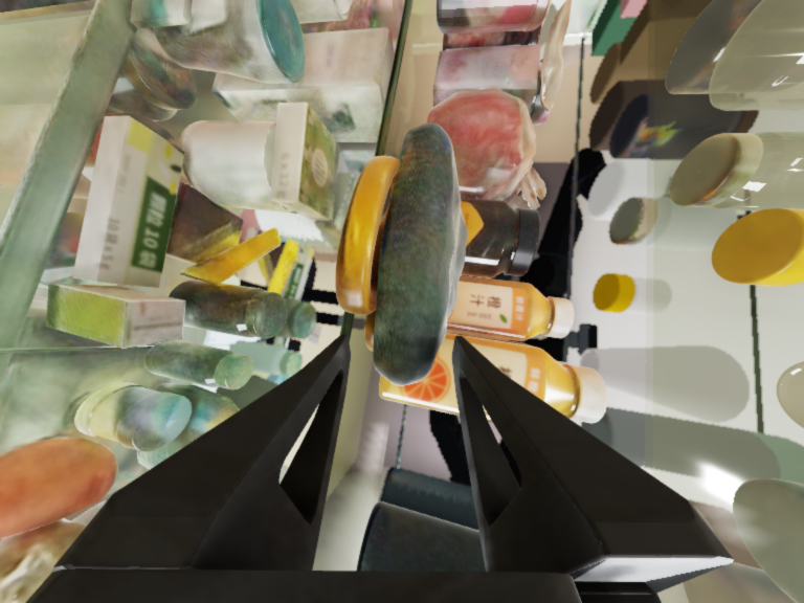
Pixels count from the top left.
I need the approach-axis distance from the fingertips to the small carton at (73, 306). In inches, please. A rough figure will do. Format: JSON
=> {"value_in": 3}
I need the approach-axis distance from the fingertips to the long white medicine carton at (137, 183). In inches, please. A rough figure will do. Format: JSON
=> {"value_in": 6}
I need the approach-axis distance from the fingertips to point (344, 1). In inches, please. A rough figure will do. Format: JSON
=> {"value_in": 12}
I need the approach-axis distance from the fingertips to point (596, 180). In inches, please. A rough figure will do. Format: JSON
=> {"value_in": 9}
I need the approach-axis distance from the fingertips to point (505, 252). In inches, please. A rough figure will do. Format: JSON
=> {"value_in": 5}
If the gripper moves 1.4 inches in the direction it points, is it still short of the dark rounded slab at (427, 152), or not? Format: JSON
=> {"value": true}
